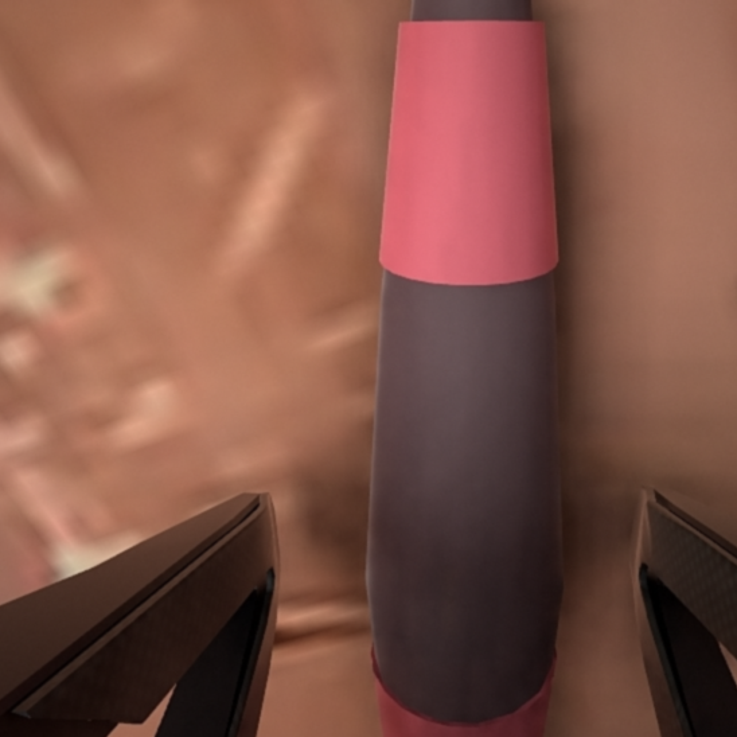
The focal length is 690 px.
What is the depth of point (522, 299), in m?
0.071
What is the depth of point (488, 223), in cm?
6.7
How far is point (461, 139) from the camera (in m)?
0.064
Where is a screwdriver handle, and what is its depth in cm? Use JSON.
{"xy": [495, 595], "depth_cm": 8.3}
